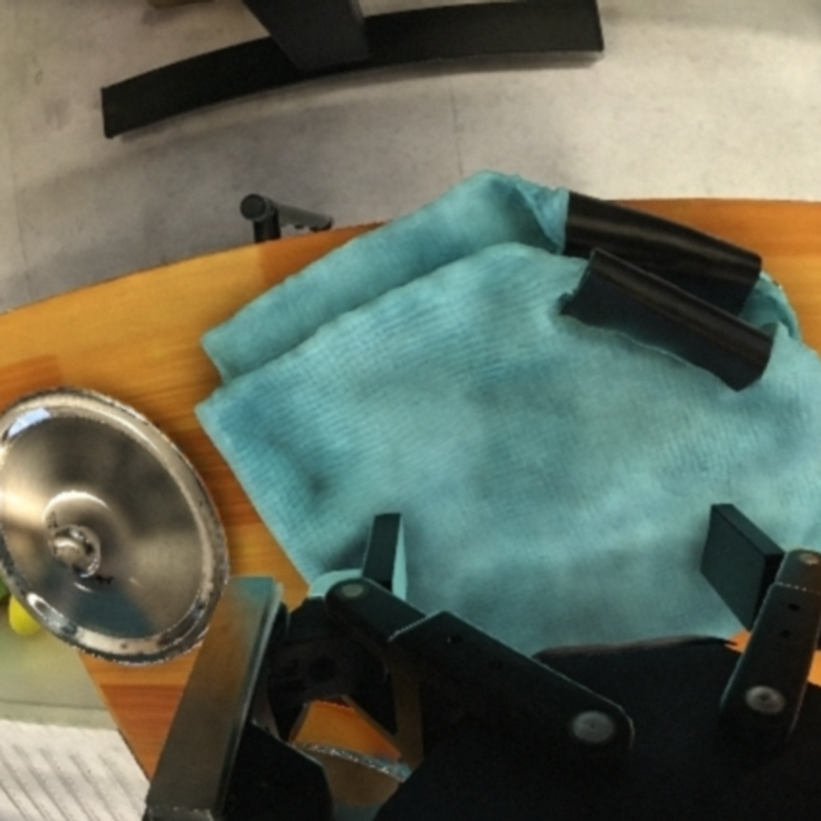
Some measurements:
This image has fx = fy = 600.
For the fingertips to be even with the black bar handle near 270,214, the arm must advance 0.15 meters.
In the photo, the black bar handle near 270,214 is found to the left of the gripper.
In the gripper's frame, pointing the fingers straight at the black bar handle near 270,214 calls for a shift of 0.12 meters to the left and 0.10 meters up.
